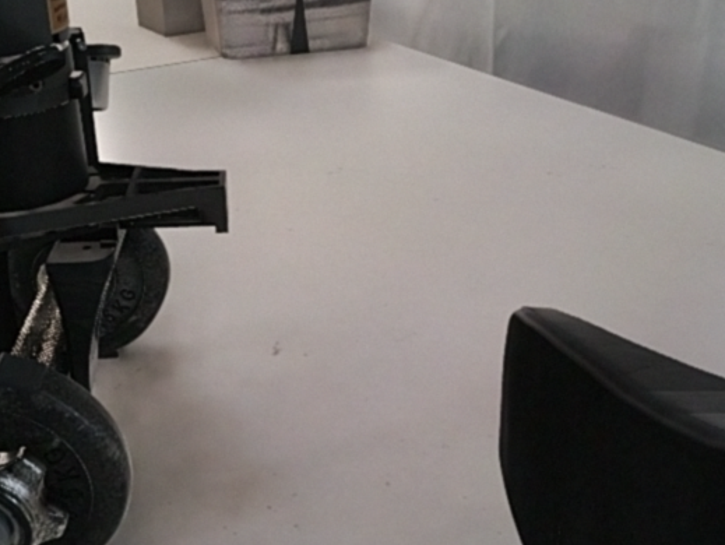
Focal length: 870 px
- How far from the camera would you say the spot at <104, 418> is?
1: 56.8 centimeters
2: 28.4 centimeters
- 2
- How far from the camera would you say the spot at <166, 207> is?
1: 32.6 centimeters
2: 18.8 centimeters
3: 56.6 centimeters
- 1
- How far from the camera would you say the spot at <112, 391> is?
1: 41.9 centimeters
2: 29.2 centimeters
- 1
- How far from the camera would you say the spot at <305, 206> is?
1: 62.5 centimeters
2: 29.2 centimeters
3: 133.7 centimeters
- 1
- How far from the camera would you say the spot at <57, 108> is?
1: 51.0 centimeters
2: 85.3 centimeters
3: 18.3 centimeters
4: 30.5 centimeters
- 4
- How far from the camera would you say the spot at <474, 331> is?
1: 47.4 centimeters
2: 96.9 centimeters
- 1
